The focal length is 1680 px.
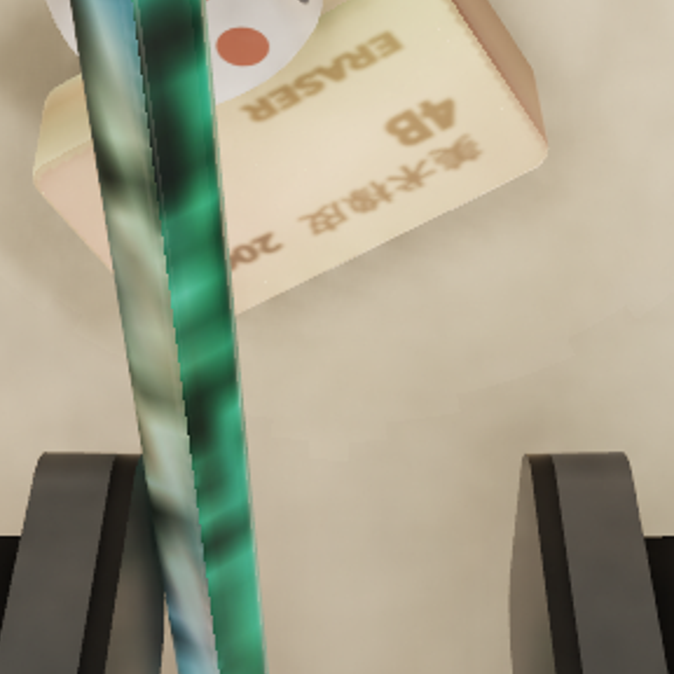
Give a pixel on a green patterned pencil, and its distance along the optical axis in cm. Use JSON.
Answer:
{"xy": [190, 375], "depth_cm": 10.4}

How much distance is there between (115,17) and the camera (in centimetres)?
8.4

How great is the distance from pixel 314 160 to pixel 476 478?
4.5 centimetres

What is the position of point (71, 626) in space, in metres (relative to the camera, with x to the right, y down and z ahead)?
(-0.016, 0.017, 0.103)

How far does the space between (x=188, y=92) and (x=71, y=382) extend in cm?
8.7

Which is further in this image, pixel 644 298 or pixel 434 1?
pixel 644 298

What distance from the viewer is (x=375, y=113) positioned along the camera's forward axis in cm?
14.6

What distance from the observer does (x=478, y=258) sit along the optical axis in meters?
0.175

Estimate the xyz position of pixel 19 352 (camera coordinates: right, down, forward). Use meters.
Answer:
(-0.032, 0.001, 0.169)

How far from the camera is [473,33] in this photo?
141mm

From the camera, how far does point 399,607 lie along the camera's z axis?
0.175m

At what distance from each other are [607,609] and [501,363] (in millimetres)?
75

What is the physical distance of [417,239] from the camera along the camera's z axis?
17.5 centimetres

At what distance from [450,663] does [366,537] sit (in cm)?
1.6

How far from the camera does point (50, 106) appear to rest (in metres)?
0.156

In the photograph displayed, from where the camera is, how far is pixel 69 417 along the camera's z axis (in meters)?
0.172
